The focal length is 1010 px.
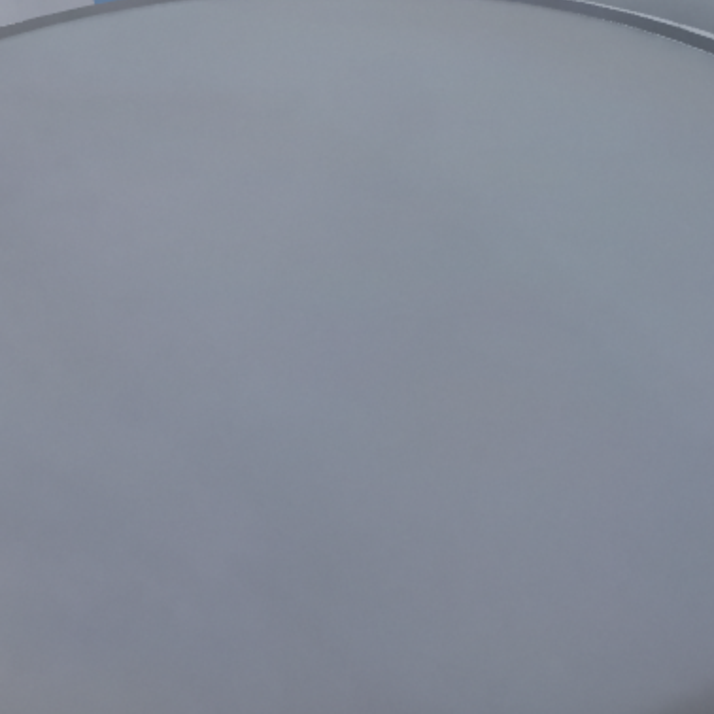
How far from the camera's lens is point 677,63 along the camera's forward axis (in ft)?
0.145

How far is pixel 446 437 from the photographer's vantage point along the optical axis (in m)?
0.026

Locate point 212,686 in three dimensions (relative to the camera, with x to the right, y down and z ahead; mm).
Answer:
(-3, 7, 21)

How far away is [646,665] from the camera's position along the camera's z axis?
0.021 m

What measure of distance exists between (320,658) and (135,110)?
2.8 centimetres

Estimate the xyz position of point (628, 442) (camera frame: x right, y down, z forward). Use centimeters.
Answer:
(0.7, 0.2, 2.6)

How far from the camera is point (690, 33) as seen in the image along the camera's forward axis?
47mm

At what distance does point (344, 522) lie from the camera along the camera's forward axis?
0.024 metres

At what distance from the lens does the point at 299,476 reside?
25mm

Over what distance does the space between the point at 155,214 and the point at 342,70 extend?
0.013 m

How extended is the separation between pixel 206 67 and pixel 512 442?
0.027m

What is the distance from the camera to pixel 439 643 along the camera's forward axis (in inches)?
0.84

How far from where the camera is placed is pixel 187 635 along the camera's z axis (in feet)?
0.072

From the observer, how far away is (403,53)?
0.150ft

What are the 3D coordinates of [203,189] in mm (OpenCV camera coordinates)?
(-5, -6, 37)

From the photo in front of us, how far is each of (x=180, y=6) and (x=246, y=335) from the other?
2.8 centimetres
